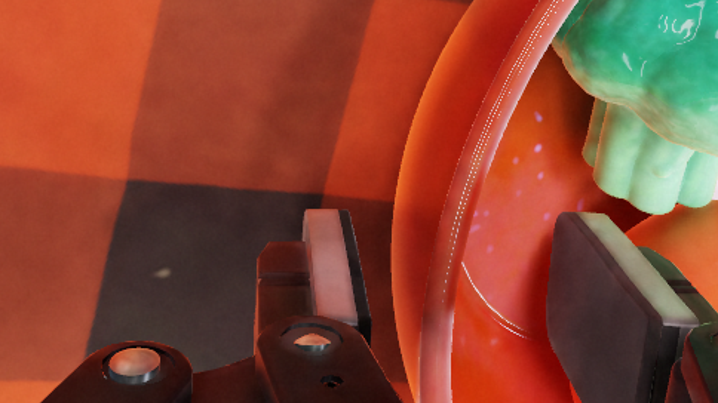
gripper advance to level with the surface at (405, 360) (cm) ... 0.8
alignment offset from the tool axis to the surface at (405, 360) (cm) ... left 0.4, down 2.1
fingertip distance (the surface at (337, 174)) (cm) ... 4.4
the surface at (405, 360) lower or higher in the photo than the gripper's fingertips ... lower
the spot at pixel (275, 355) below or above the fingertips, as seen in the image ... below
